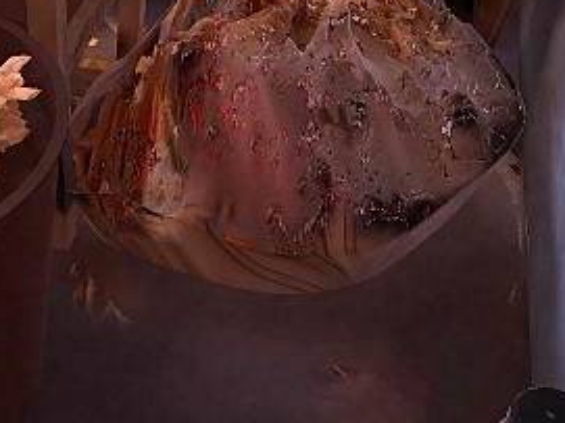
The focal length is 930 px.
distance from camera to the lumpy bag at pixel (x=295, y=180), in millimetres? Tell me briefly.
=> Maybe 1013 mm.
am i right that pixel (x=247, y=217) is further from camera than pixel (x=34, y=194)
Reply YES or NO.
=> YES.
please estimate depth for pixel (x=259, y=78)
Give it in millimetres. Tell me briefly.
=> Around 1008 mm.
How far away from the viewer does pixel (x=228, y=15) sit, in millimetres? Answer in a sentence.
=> It's roughly 1076 mm from the lens.
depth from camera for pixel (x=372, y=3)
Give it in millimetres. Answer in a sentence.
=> That's 1206 mm.
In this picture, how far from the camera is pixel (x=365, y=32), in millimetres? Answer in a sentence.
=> The camera is 1122 mm from pixel (x=365, y=32).
